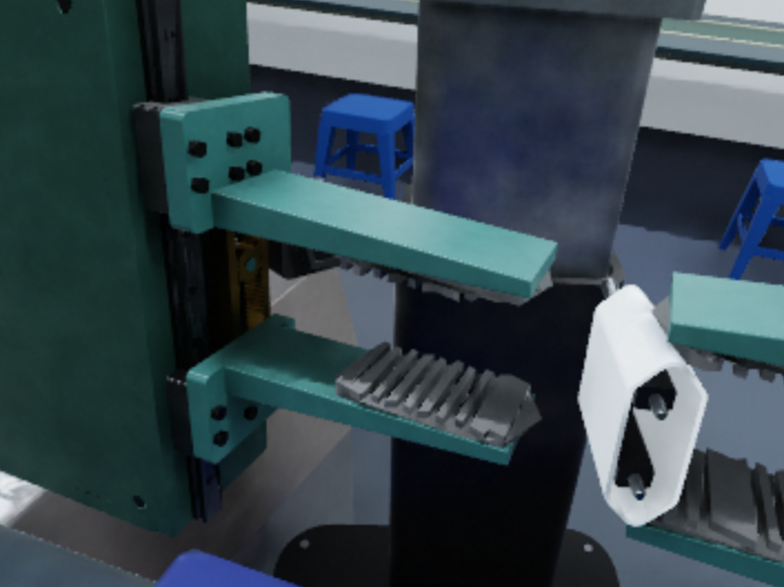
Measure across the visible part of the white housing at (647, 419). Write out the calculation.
Physical span ~ 4.2 cm
Edge pixels: (614, 293), (671, 506)
Span in the image = sqrt((671 - 614)**2 + (506 - 293)**2) = 220 px
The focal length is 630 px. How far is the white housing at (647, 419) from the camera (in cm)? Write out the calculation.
Depth = focal length * physical span / span in the image = 630 * 4.2 / 220 = 12.0 cm
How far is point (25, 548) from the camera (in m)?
0.45
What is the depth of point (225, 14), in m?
0.15
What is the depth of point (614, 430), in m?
0.11
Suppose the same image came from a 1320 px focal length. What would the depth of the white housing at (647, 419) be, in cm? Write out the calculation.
Depth = focal length * physical span / span in the image = 1320 * 4.2 / 220 = 25.2 cm
